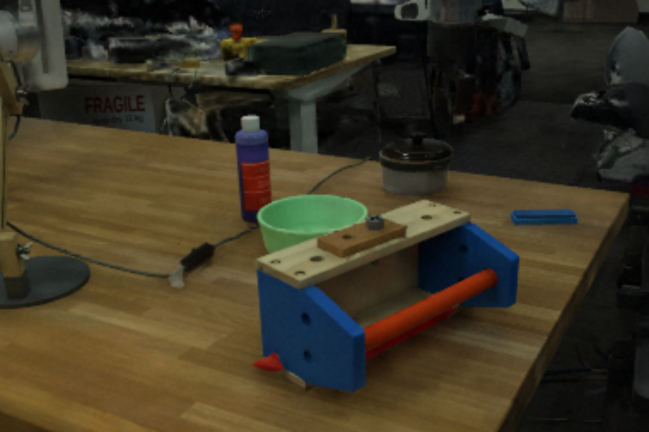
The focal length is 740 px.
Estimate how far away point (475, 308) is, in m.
0.88
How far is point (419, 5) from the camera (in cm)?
113.8
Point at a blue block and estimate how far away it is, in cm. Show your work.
Position in the image: (516, 216)
Edges: (510, 217), (577, 217)
Size in pixels = 577 - 510 = 67 px
Actual size ≈ 10.0 cm
Depth = focal length · actual size / size in pixels = 740 · 10.0 / 67 = 110.4 cm
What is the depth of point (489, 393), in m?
0.71
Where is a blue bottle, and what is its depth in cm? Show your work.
Position in the image: (251, 176)
Edges: (237, 177), (269, 175)
Size in pixels = √((269 - 237)² + (177 - 175)²) = 32 px
Actual size ≈ 5.0 cm
Depth = focal length · actual size / size in pixels = 740 · 5.0 / 32 = 115.6 cm
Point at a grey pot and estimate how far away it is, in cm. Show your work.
Position in the image: (395, 178)
Edges: (381, 171), (447, 179)
Size in pixels = √((447 - 381)² + (179 - 171)²) = 66 px
Actual size ≈ 11.4 cm
Depth = focal length · actual size / size in pixels = 740 · 11.4 / 66 = 127.8 cm
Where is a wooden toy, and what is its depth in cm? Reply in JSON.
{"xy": [318, 294], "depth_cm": 67.8}
